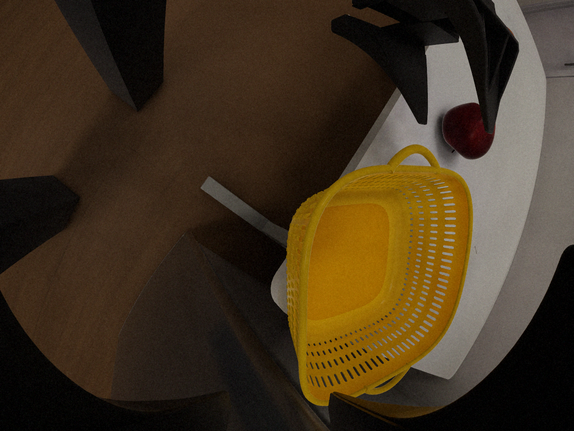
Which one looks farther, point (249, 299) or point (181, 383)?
point (249, 299)

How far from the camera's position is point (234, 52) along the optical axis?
0.890 m

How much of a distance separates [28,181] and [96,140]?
30.5cm

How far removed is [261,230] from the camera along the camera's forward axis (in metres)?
1.027

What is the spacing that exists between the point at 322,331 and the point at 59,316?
42.87 inches

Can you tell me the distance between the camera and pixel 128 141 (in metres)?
0.792

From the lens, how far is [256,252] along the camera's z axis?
3.501 ft

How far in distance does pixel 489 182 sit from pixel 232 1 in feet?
3.591

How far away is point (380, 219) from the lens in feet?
0.908

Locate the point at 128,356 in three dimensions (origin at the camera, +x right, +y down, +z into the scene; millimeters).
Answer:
(-420, 372, 558)

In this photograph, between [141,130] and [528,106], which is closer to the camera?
[528,106]

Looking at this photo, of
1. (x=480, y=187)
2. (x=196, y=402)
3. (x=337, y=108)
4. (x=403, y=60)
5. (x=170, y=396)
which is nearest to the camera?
(x=196, y=402)

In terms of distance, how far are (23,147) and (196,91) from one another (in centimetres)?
69.1

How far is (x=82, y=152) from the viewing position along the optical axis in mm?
725

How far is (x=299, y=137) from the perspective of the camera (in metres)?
1.065

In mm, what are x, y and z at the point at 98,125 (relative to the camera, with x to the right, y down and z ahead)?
(-649, -311, 734)

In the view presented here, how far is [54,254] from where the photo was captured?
719 millimetres

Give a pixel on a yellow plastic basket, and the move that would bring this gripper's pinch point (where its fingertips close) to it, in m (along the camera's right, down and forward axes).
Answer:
(345,292), offset (0.066, 0.001, 0.174)
